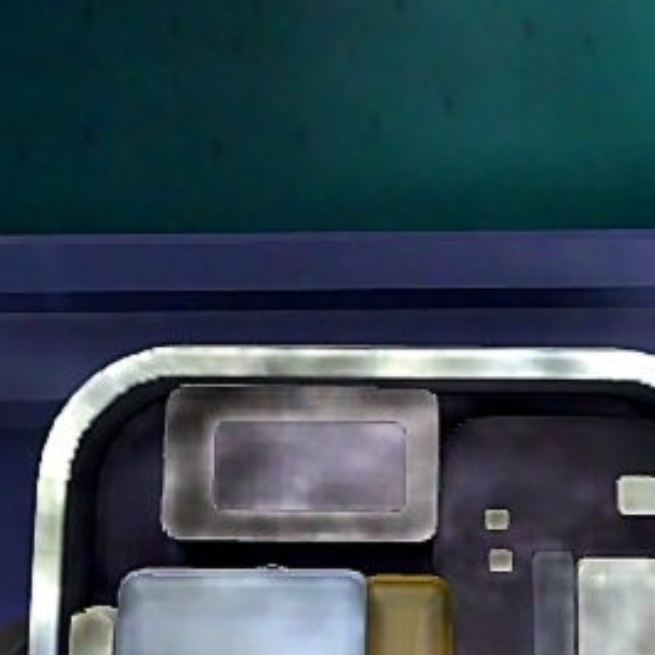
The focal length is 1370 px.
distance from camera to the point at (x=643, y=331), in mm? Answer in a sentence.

Measured from the camera, the point at (x=643, y=331) is 123 mm away.

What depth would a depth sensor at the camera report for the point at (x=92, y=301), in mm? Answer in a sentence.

The image puts the point at (x=92, y=301) at a depth of 115 mm.

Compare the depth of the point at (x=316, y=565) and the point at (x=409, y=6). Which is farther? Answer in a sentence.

Out of the point at (x=316, y=565) and the point at (x=409, y=6), the one further from the camera is the point at (x=409, y=6).

